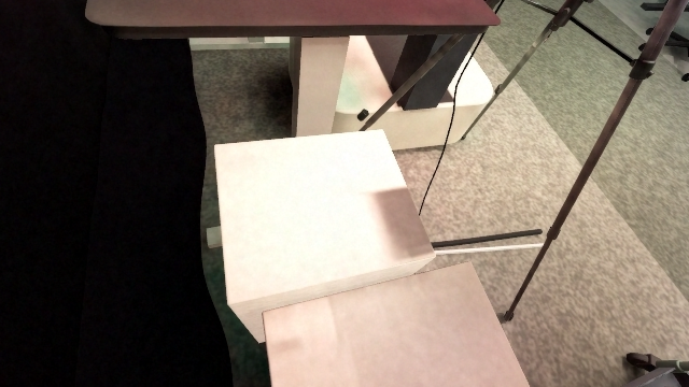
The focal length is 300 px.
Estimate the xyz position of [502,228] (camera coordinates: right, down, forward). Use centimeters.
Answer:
(66.7, 14.8, 128.1)

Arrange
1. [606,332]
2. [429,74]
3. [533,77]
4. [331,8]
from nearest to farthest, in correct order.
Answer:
[331,8], [429,74], [606,332], [533,77]

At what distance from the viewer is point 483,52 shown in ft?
6.44

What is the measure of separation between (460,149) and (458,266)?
1066mm

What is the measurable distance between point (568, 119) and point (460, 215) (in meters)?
1.07

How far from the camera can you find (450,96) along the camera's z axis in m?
1.19

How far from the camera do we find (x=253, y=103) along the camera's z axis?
139.4cm

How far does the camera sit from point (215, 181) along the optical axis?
1.16 meters

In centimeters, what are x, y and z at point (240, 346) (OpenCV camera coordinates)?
(-30.9, 45.6, 89.9)

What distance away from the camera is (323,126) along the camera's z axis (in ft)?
2.19

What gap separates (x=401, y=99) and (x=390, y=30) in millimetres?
645

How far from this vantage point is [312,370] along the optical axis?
41.3 centimetres

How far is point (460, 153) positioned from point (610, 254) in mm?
766

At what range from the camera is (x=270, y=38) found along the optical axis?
1610 mm

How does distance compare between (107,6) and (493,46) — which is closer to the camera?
(107,6)

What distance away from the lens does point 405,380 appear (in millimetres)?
427

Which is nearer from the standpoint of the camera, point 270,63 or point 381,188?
point 381,188

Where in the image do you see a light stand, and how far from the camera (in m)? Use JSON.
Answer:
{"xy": [568, 8], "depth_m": 0.568}
